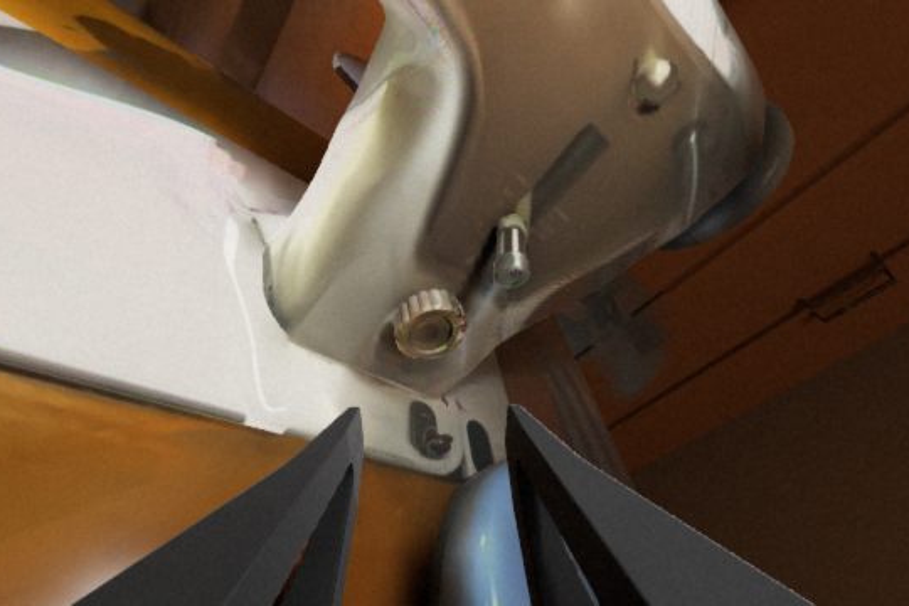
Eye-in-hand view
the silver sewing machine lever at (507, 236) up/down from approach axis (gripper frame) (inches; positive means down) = -1.6
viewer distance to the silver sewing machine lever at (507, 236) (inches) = 5.5
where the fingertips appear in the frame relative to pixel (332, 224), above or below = below
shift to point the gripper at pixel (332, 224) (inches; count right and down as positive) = (-1.5, -1.5)
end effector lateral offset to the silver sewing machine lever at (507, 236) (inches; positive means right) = +1.0
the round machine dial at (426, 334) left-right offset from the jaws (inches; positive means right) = -0.1
